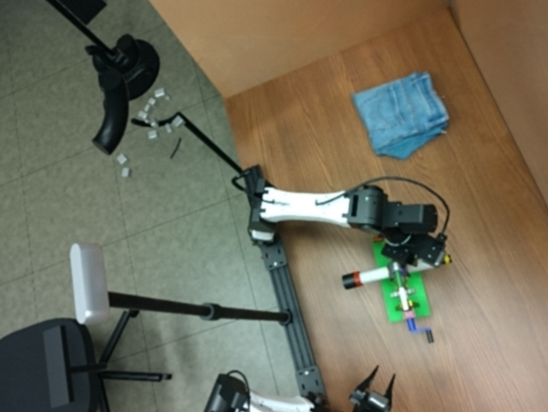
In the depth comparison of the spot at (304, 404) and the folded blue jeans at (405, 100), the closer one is the spot at (304, 404).
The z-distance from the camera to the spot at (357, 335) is 1.3 m.
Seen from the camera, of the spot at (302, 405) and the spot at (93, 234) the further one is the spot at (93, 234).
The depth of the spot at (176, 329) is 2.2 m.
